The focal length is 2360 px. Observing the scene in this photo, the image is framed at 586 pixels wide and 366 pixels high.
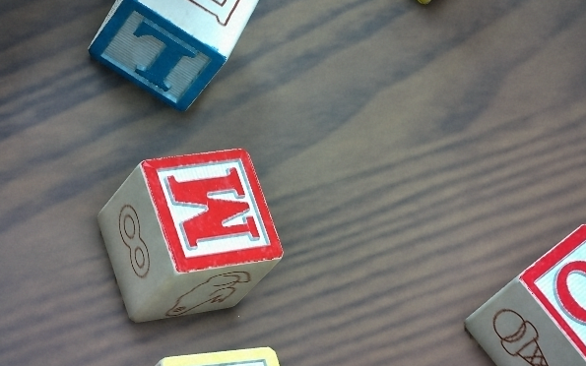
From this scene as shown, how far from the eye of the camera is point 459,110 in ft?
2.123

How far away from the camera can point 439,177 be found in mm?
634

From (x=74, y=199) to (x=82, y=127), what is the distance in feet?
0.069

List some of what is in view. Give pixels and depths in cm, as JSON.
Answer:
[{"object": "block", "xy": [190, 232], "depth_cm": 55.5}]

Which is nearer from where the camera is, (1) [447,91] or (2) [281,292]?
(2) [281,292]

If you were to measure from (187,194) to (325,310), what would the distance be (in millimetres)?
59

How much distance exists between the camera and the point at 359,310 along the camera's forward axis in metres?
0.603

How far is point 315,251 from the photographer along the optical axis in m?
0.605

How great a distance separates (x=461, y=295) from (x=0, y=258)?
0.416ft

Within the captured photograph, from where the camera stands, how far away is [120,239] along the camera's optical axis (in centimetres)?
57.1

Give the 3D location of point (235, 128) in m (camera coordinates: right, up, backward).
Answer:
(-0.015, 0.014, -0.612)

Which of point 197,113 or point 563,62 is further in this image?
point 563,62

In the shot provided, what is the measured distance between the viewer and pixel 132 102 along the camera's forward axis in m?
0.602

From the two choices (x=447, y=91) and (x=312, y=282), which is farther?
(x=447, y=91)

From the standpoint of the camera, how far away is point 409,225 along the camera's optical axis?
0.622 meters

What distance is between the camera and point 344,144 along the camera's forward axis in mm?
625

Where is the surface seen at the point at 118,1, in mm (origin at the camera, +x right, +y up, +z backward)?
(-44, 46, -596)

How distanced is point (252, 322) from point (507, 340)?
68 mm
